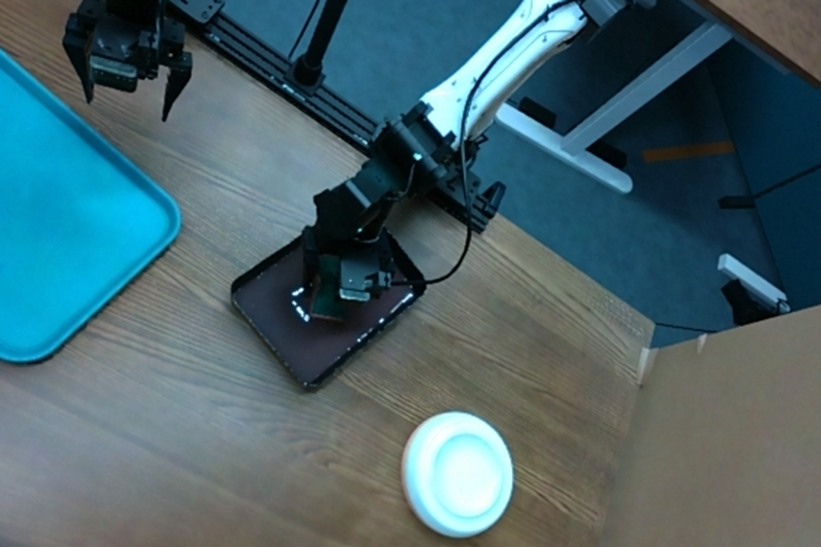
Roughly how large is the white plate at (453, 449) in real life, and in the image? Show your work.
Physical size ≈ 17.8 cm
Edges: (459, 413), (459, 536)
Size in the image = 536 - 413 = 123 px
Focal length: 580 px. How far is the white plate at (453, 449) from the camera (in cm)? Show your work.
Distance = focal length × physical size / size in the image = 580 × 17.8 / 123 = 83.9 cm
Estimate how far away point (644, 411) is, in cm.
103.9
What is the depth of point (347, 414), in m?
0.850
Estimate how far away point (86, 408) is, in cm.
72.2
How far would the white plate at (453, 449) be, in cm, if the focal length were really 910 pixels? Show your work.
Distance = focal length × physical size / size in the image = 910 × 17.8 / 123 = 131.7 cm
